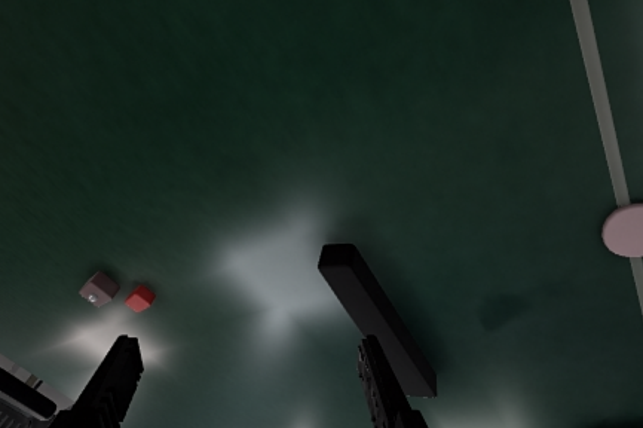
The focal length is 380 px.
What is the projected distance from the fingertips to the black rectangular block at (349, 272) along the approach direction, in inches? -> Roughly 2.2 inches ahead of the tips.
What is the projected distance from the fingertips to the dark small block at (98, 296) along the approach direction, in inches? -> Roughly 5.0 inches ahead of the tips.
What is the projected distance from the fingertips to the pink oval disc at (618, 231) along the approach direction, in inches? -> Roughly 1.3 inches ahead of the tips.
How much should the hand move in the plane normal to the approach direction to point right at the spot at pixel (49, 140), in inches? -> Go 4.4 inches left and 2.3 inches up.
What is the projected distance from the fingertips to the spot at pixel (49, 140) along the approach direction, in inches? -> Roughly 4.1 inches ahead of the tips.
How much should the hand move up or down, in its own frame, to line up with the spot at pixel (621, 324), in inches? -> Go 0.8 inches down.
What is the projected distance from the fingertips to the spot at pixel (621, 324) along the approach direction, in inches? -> Roughly 1.7 inches ahead of the tips.
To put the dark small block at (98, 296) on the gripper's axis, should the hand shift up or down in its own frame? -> It's down.
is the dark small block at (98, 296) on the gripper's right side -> No.
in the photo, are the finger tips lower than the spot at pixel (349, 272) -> Yes.
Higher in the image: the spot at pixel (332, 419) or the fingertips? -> The fingertips are higher in the image.
